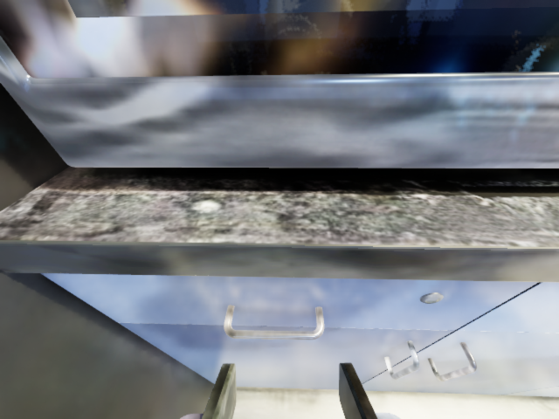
Prompt: How far from the camera would you say the flat panel seen at (548, 393) is in cm? Round it. Return JSON.
Response: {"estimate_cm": 63}

Prompt: What distance is the spot at (416, 30) from the camera at in cm? Round it. Return JSON.
Response: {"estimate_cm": 11}

Prompt: what depth is the spot at (552, 321) at
(Unit: cm) Round it. Return JSON.
Response: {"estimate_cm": 24}

Prompt: Please estimate how far the spot at (440, 46) lies from the flat panel seen at (548, 393). (Unit: cm) Round it. Return JSON.
Response: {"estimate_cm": 112}

Prompt: Less than 20 cm from the camera: is that where the spot at (440, 46) is? Return JSON.
Response: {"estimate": true}

Prompt: closest to cam between the spot at (438, 348) and the spot at (392, 179)? Return JSON.
Response: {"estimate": "spot at (392, 179)"}

Prompt: Let me know how far beyond the spot at (201, 193) the spot at (220, 346) sits along the viewing direction. (Unit: cm) Round it. Return JSON.
Response: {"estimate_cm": 17}

